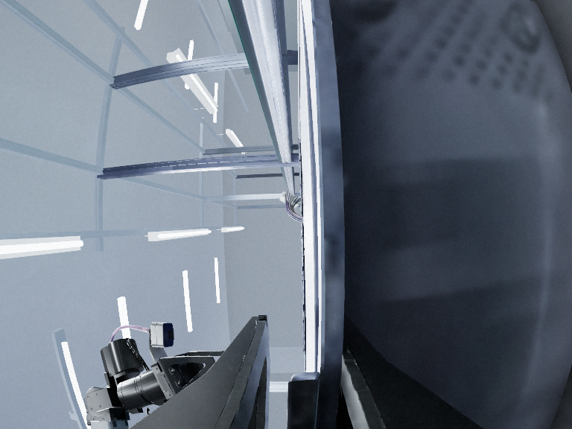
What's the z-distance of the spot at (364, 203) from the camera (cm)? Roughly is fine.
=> I'd say 10cm.
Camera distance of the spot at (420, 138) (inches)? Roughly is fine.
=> 4in from the camera.
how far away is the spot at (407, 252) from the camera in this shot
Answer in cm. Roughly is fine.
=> That's 10cm.
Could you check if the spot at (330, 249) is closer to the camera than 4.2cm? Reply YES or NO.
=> NO.
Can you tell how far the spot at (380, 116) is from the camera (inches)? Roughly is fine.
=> Approximately 4in.
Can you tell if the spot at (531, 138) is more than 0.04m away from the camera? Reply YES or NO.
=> YES.
